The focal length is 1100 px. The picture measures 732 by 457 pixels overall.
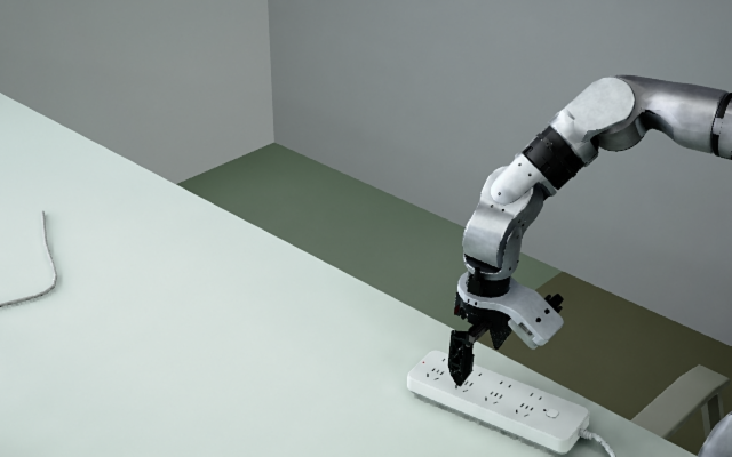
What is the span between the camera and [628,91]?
1.15 meters

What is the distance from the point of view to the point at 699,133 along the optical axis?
1.11 metres

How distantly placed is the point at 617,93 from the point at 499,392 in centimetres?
37.6

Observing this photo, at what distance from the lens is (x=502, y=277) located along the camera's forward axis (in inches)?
46.91

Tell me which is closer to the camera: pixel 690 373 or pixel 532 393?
pixel 532 393

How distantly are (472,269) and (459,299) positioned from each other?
0.06 meters

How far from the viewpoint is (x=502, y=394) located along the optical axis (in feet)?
4.22

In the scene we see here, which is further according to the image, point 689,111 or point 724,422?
point 724,422

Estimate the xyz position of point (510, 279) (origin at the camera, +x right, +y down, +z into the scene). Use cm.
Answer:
(16.3, 5.7, 124.2)

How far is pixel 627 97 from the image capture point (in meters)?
1.15

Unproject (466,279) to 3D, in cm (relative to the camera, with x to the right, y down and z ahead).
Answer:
(11.3, 5.7, 124.0)

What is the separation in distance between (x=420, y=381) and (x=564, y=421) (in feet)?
0.58

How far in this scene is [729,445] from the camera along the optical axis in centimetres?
127.5

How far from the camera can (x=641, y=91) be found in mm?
1156

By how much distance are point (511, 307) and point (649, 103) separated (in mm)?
261

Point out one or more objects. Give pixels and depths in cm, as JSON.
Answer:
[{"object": "white power strip", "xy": [503, 395], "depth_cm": 128.5}]

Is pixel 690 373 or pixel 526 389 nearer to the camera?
pixel 526 389

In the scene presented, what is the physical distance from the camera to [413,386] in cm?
131.6
